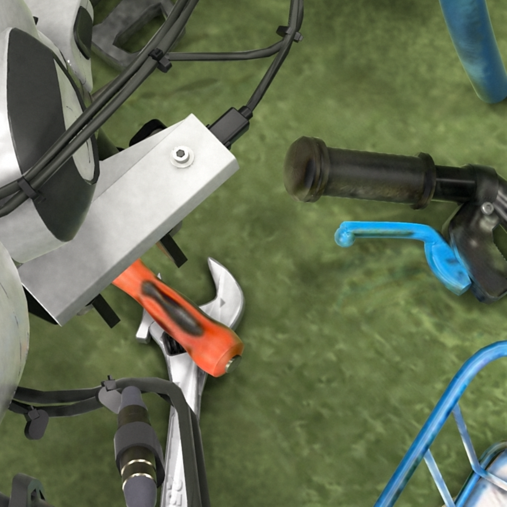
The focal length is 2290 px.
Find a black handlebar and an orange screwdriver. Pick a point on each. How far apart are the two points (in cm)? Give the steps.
Black handlebar: at (460, 245), depth ≈ 147.0 cm
Orange screwdriver: at (224, 353), depth ≈ 146.2 cm
Difference in the image plane ≈ 16.6 cm
Depth difference = 147.0 − 146.2 = 0.8 cm
Distance = √(difference in the image plane² + depth difference²) = √(16.6² + 0.8²) = 16.6 cm
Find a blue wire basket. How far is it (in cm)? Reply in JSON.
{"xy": [438, 414], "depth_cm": 131.3}
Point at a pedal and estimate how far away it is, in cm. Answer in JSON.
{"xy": [135, 8], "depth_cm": 157.9}
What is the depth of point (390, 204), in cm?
153.1
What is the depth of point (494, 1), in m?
1.571
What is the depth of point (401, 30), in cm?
157.2
